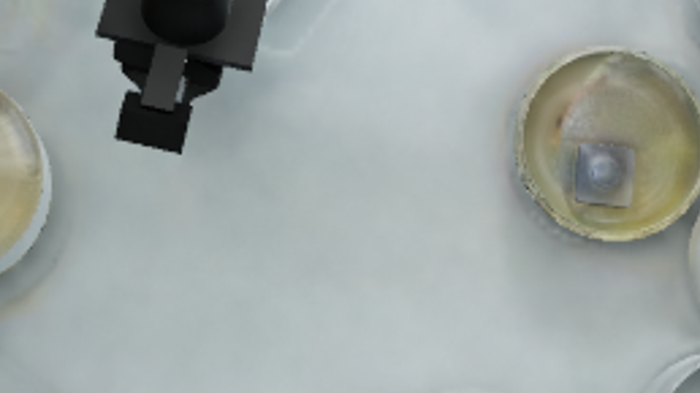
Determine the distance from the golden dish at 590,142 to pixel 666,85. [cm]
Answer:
My estimate is 7 cm.
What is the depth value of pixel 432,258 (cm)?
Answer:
122 cm.
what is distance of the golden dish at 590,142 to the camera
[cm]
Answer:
Somewhere near 124 cm.
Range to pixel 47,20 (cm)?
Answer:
Pixel 47,20 sits about 121 cm away.
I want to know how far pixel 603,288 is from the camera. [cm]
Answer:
Pixel 603,288 sits about 123 cm away.
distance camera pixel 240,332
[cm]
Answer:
It's about 120 cm away.
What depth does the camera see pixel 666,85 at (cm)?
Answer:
Roughly 124 cm from the viewpoint.
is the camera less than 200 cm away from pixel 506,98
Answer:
Yes
